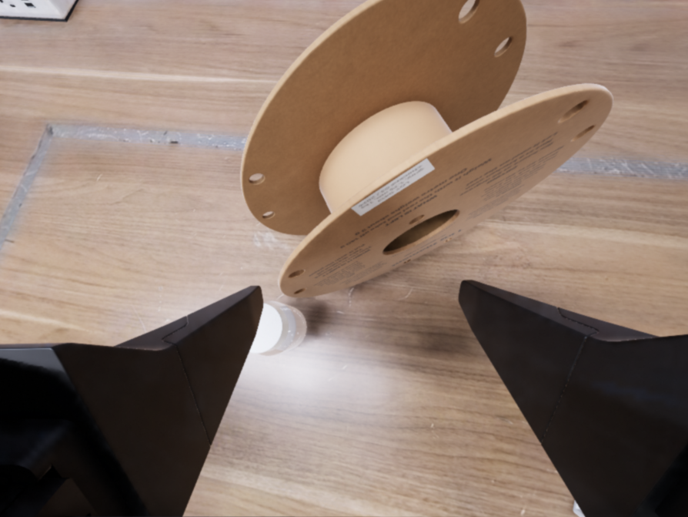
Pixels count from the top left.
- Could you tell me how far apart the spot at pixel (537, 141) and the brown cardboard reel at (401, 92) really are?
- 7.0 cm
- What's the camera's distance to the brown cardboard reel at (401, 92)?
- 14.0 cm
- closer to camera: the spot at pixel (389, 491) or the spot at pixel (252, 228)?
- the spot at pixel (389, 491)
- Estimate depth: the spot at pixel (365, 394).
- 23.9 cm
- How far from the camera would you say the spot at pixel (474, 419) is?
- 23.2 cm
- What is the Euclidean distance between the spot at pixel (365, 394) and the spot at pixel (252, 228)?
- 21.4 cm
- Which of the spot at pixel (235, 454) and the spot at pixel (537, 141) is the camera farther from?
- the spot at pixel (235, 454)
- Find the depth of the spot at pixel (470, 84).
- 16.0 cm
